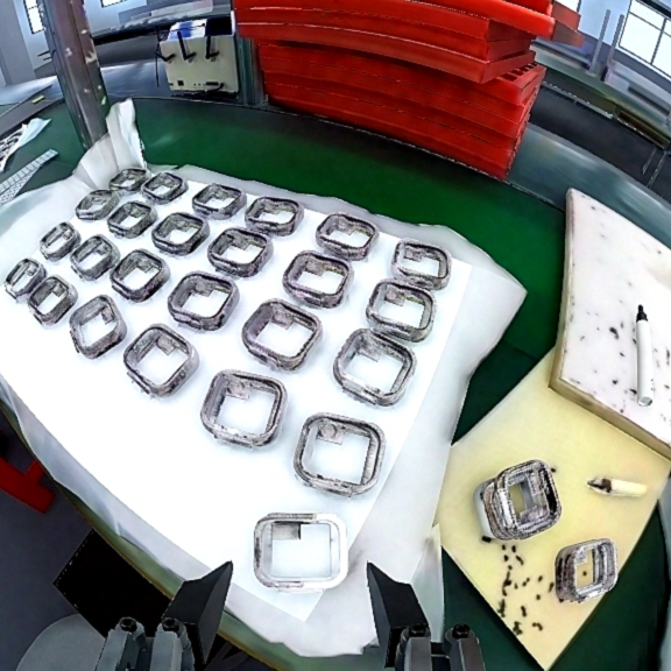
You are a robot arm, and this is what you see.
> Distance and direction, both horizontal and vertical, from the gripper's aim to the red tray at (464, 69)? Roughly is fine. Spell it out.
right by seventeen centimetres / up by forty centimetres
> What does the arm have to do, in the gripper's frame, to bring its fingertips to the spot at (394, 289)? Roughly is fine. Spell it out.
right by seven centimetres / up by sixteen centimetres / forward by eleven centimetres
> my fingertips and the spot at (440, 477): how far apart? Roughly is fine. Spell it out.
twelve centimetres
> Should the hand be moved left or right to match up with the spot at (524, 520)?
right
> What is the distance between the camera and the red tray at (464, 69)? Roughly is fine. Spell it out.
twenty-eight centimetres
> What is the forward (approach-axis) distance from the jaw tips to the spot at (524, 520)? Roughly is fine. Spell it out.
five centimetres
